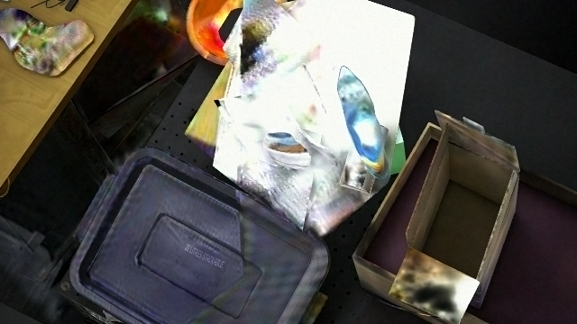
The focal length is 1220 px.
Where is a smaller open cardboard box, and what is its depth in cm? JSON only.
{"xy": [467, 185], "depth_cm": 178.3}
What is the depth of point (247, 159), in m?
1.869
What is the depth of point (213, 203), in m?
1.873
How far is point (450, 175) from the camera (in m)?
1.787
